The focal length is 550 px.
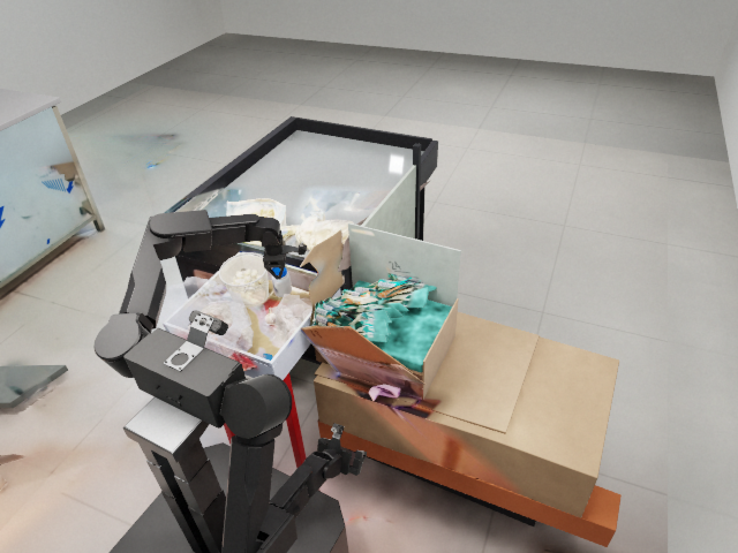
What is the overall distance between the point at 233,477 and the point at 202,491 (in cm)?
22.1

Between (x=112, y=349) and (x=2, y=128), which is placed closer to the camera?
(x=112, y=349)

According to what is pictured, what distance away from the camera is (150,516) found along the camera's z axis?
175.5cm

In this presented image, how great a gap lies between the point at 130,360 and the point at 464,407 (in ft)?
3.043

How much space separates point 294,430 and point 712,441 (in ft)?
5.427

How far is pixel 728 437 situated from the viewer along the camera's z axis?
7.174 feet

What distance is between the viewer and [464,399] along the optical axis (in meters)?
1.642

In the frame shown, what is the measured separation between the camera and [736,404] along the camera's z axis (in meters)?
2.304

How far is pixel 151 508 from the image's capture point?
5.827 ft

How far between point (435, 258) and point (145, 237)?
840 millimetres

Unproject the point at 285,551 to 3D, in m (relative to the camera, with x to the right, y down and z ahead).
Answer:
(-0.199, 0.655, 1.299)

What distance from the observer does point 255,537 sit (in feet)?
3.986

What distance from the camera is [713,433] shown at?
2.201 m

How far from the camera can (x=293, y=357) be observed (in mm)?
1666

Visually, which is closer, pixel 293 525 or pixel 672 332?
pixel 293 525

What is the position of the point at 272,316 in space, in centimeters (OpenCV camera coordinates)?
(-31.8, 13.1, 180.1)

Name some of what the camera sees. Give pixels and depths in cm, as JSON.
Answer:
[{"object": "dark grey slab", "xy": [17, 381], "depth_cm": 243.8}, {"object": "cardboard box", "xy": [437, 263], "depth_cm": 167.9}, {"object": "tan rectangular slab", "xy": [483, 364], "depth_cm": 174.4}, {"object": "tray", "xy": [286, 361], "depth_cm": 163.0}]

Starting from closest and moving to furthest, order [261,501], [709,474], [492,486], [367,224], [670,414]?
[261,501]
[492,486]
[367,224]
[709,474]
[670,414]
